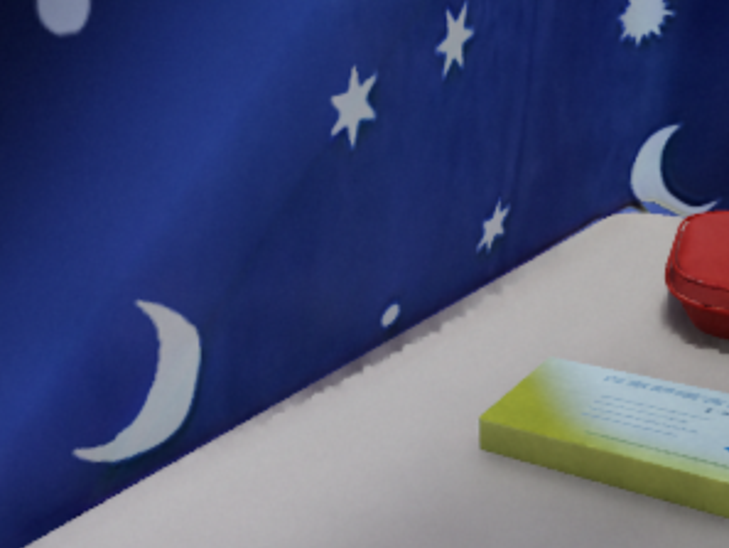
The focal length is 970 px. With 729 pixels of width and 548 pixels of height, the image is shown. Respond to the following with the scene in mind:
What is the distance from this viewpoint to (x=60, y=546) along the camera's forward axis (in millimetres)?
334

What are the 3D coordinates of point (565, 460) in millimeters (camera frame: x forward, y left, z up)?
(354, -74, -70)

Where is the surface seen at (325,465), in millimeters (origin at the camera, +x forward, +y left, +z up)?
(375, 16, -76)

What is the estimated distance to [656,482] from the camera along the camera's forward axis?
1.099 ft

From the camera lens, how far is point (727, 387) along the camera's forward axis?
0.414 metres

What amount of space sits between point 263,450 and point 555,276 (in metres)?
0.232

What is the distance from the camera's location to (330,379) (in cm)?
44.7

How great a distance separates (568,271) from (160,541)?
30.9 centimetres

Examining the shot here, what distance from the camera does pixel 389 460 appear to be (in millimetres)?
375

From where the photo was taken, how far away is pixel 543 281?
0.547 metres

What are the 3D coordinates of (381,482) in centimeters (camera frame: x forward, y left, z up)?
(36.0, -0.6, -8.0)

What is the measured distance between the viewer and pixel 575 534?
32.2 cm

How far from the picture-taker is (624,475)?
34.2 centimetres

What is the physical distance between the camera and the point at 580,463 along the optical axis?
35.1 centimetres
